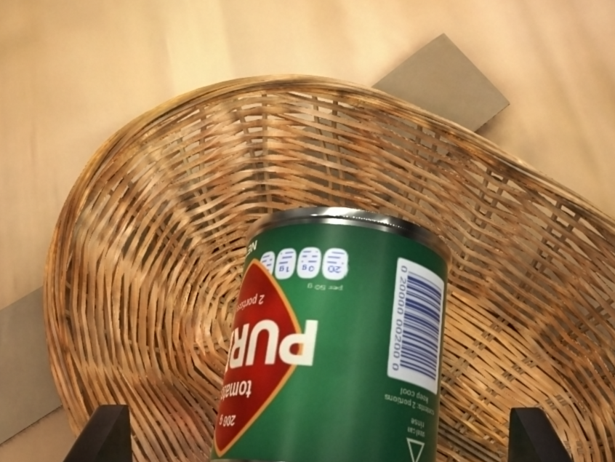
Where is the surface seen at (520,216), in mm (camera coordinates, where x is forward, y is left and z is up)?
(252, -71, 5)

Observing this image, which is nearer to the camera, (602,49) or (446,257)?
(446,257)

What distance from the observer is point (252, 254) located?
23.1 cm

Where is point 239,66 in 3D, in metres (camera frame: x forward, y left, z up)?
(0.326, 0.029, 0.071)

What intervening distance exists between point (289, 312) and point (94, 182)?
0.262ft

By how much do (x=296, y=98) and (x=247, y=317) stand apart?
0.266 ft

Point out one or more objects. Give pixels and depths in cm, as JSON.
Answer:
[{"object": "green can", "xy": [352, 289], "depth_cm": 20.9}, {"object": "brown basket", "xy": [177, 438], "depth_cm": 24.2}]

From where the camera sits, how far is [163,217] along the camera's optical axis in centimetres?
26.7

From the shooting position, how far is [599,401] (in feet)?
0.854

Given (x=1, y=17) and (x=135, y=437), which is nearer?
(x=135, y=437)

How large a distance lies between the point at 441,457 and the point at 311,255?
0.092 metres

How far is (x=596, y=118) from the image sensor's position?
312 millimetres

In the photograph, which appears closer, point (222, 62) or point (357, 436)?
point (357, 436)

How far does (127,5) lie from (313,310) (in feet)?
0.650

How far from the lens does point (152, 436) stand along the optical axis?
0.752 ft

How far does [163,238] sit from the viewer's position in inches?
10.54

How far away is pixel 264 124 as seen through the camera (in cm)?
26.3

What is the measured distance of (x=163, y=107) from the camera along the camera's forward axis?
0.250 metres
